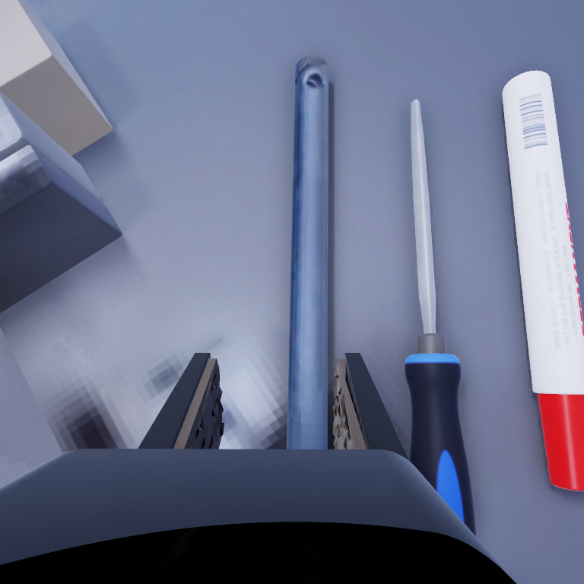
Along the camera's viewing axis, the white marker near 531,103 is 15 cm out.
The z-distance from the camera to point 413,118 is 16 cm.
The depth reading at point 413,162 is 16 cm.
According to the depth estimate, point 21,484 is 2 cm from the camera.
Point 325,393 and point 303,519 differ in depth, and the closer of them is point 303,519.
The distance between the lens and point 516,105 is 15 cm.
